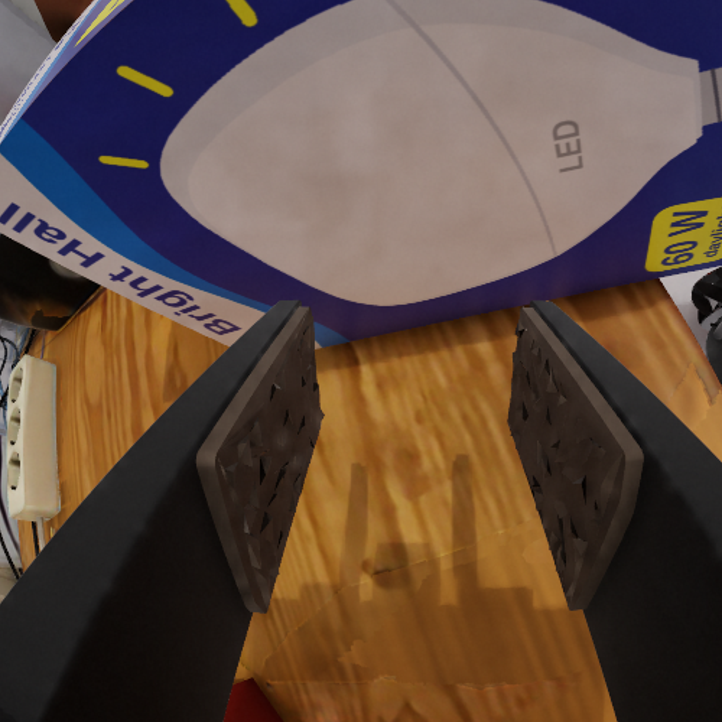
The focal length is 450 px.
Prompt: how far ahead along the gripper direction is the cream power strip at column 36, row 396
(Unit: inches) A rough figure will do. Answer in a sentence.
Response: The approach-axis offset between the TCP and the cream power strip at column 36, row 396 is 8 in.

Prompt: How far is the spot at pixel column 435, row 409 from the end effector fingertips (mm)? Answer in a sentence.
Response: Measured from the fingertips, the spot at pixel column 435, row 409 is 123 mm away.

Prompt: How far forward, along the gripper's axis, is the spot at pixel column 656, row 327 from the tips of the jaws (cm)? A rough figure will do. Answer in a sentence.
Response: Along the tool axis, the spot at pixel column 656, row 327 sits beyond the tool tip by 9 cm.

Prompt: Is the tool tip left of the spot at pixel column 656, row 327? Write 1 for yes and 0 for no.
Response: 1

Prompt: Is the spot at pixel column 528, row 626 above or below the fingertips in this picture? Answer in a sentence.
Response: The spot at pixel column 528, row 626 appears below the fingertips in the picture.

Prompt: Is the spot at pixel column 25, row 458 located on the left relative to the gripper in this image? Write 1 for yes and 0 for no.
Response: 1

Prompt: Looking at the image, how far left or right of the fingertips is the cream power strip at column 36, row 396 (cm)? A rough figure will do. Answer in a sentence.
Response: Relative to the jaws, the side-to-side position of the cream power strip at column 36, row 396 is 36 cm left.

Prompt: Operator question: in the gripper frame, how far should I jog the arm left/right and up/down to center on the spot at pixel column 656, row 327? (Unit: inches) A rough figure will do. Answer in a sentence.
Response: Aligning the claw with the spot at pixel column 656, row 327 in the tool frame takes 4 in right and 1 in down.

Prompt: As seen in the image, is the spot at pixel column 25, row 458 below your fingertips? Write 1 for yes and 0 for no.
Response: 1.

